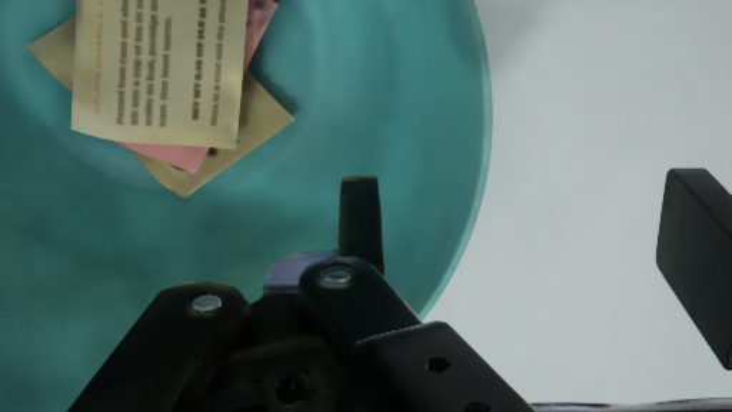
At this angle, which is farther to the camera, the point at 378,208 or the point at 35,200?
the point at 35,200

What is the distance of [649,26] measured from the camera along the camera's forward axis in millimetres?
262

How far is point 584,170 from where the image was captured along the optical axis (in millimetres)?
282

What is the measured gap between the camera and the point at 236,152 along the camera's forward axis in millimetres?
256

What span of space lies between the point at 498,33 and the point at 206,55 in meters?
0.09

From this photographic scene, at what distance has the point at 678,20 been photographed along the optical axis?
26.2 cm

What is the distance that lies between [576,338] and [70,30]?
7.89 inches

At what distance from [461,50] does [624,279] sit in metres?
0.14

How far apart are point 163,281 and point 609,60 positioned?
0.511 feet

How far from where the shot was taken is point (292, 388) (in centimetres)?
12.2

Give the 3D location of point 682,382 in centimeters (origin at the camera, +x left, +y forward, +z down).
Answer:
(-11.9, 32.1, 6.7)

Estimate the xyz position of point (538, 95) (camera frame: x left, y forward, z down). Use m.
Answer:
(-0.055, 0.270, -0.035)

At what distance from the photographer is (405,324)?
0.11 meters

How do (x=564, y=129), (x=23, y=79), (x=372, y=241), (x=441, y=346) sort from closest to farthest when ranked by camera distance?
(x=441, y=346), (x=372, y=241), (x=23, y=79), (x=564, y=129)

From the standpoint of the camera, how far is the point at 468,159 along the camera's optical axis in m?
0.20

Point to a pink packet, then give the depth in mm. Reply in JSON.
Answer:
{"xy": [162, 152], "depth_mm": 249}

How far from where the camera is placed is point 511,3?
0.844 feet

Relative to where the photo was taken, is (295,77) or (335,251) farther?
(295,77)
